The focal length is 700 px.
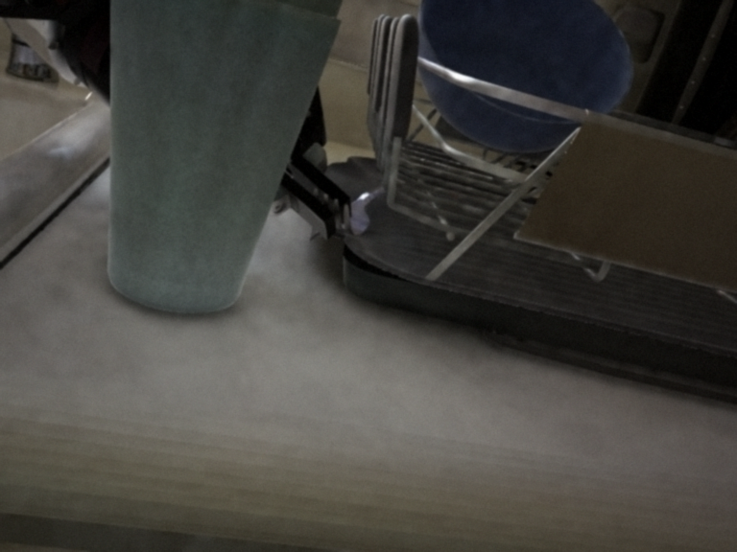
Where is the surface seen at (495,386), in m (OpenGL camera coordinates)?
(0.056, -0.049, -0.306)

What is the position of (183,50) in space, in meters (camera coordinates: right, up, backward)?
(-0.064, 0.078, -0.241)

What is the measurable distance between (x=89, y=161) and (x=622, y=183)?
31.2cm

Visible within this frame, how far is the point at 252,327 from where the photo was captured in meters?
0.297

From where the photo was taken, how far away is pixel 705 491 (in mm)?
270

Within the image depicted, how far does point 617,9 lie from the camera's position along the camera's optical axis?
0.812 meters

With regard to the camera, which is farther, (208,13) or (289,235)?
(289,235)

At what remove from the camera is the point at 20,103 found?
0.605m

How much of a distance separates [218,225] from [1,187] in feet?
0.405

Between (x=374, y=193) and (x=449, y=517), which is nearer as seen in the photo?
(x=449, y=517)

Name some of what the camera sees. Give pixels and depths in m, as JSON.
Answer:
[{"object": "dish rack", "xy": [497, 259], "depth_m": 0.424}, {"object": "cup", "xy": [197, 205], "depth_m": 0.267}]

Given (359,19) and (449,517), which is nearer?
(449,517)

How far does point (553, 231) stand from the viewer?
0.316 meters

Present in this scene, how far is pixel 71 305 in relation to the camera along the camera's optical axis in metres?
0.273

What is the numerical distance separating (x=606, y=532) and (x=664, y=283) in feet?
0.900

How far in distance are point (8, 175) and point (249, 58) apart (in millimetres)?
166

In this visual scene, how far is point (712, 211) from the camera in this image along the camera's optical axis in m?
0.315

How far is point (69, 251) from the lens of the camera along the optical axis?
0.320 m
